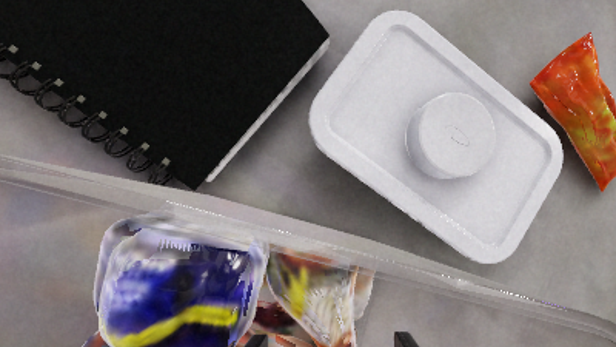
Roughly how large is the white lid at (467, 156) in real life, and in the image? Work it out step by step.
Physical size ≈ 15.7 cm
Edge pixels: (340, 62), (538, 209)
Size in pixels = √((538 - 340)² + (209 - 62)²) = 247 px
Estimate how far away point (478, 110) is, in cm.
17.0
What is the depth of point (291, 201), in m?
0.20
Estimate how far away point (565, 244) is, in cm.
23.4
